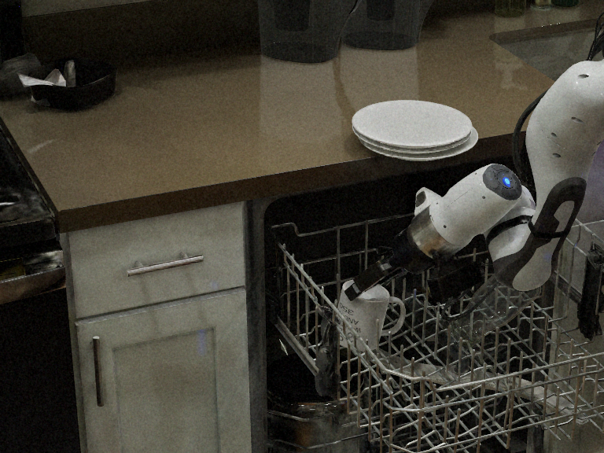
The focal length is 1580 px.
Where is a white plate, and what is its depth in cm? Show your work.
Location: (395, 117)
Edges: (352, 124), (471, 124)
Apparent span = 471 - 352 = 119 px
Actual span ≈ 20.2 cm
Distance = focal length · actual span / apparent span = 1580 · 20.2 / 119 = 268.2 cm
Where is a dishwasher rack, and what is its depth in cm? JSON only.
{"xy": [460, 372], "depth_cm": 256.0}
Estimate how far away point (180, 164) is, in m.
2.615
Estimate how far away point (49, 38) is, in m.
3.004
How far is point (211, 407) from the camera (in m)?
2.742
